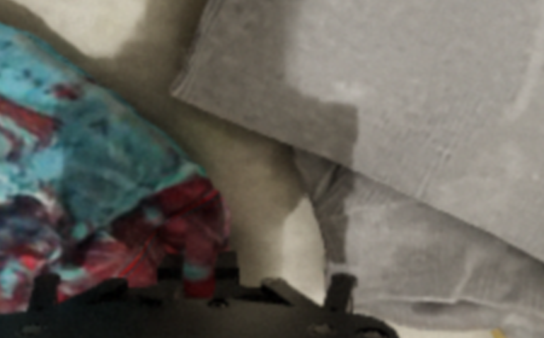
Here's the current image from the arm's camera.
[request] Which is the more distant of pixel (139, 249) and pixel (359, 78)?
[reply] pixel (139, 249)
[request] How far off is pixel (78, 218) from whoever took this picture, in metres? Number only.
[reply] 0.149
[request] How far away does pixel (245, 336) sit from the point where this was shot, in metres? Number only.
[reply] 0.096
[request] What is the distance between the camera and pixel (141, 158), in metres? Number only.
[reply] 0.147
[request] Pixel (281, 283) — depth, in metres? Number only.
[reply] 0.135
[request] How far away does pixel (349, 1) sit from the point where this was shot, in metres? Number only.
[reply] 0.134
[request] Estimate, in the real 3D scene, the distance from pixel (245, 336) to pixel (359, 78). Answer in metres. Number only.
[reply] 0.080
